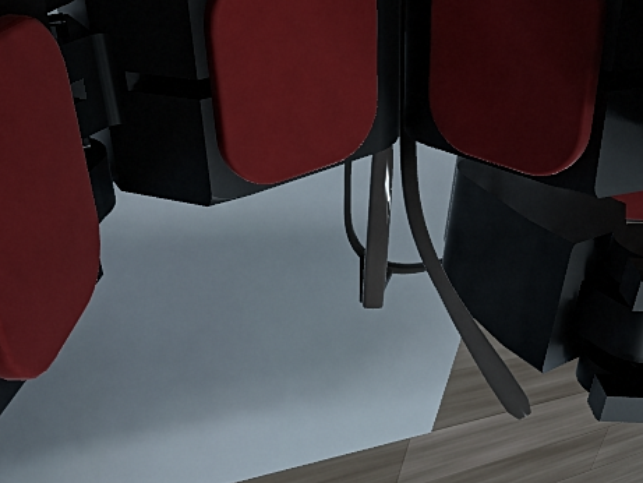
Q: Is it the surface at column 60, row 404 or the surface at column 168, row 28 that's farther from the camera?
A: The surface at column 60, row 404
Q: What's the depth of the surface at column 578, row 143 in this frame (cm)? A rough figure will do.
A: 11 centimetres
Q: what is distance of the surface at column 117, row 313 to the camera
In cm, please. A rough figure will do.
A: 42 centimetres
